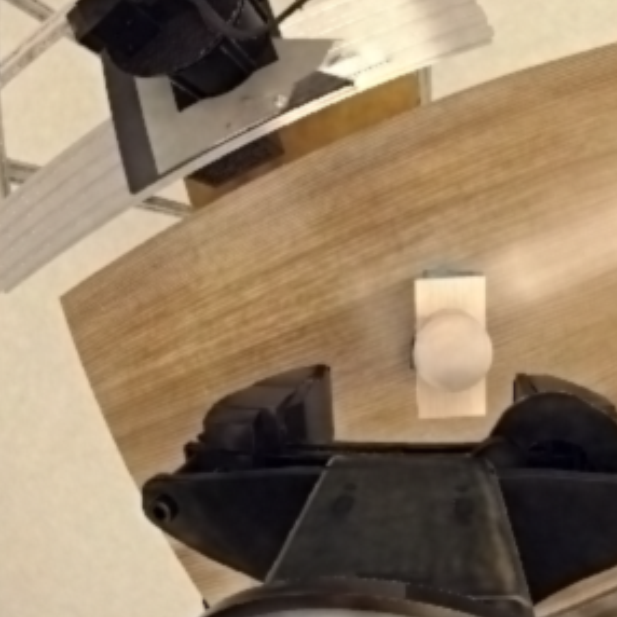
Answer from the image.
Prompt: please estimate depth for the natural wood cylinder at (x=451, y=363)
Answer in a sentence.
Response: In this image, the depth of the natural wood cylinder at (x=451, y=363) is roughly 0.165 m.

Prompt: With the spot at (x=350, y=467) as zero, what's the depth of the spot at (x=225, y=348)? Answer in a sentence.
Response: The camera's distance to the spot at (x=225, y=348) is greater than its distance to the spot at (x=350, y=467) by 0.276 m.

Prompt: Estimate the camera's range to the spot at (x=147, y=35). Answer in a sentence.
Response: Seen from the camera, the spot at (x=147, y=35) lies at a depth of 0.263 m.

Prompt: The spot at (x=609, y=106): more than 0.45 m from the lens or not? Answer yes or no.
Response: No.

